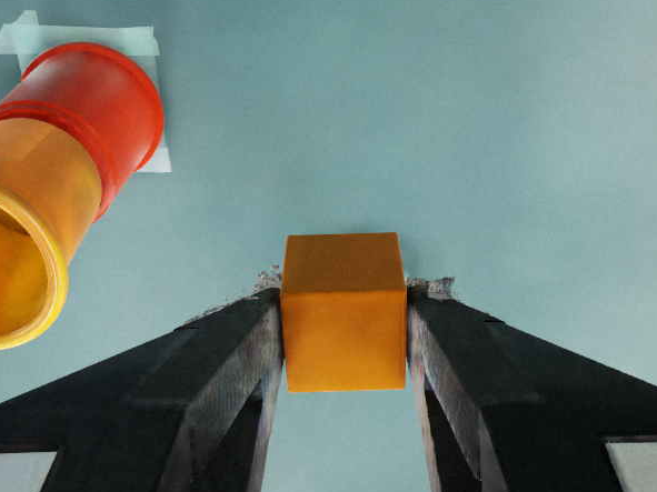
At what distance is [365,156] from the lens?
1.127 feet

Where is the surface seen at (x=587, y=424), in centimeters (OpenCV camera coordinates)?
(3.0, 2.1, 8.5)

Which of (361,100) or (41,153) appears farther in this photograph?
(361,100)

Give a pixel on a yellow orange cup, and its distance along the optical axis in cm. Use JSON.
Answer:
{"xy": [18, 267], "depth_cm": 26.3}

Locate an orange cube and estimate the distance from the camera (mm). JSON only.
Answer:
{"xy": [337, 309], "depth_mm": 146}

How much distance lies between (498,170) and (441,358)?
0.245m

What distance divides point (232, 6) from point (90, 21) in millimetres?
60

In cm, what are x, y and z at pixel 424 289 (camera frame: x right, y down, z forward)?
(2.0, 0.9, 15.4)

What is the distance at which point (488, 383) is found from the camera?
0.097m

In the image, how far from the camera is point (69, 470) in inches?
3.19

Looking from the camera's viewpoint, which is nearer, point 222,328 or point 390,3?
point 222,328

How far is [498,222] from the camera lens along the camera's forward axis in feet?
1.178

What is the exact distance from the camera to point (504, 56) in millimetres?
320

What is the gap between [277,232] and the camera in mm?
364

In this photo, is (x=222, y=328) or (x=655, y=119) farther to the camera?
(x=655, y=119)

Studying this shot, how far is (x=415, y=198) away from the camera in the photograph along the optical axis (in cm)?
35.4

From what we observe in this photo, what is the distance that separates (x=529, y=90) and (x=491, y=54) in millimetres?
24

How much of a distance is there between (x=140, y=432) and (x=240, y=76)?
0.849 feet

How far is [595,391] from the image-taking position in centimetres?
9.2
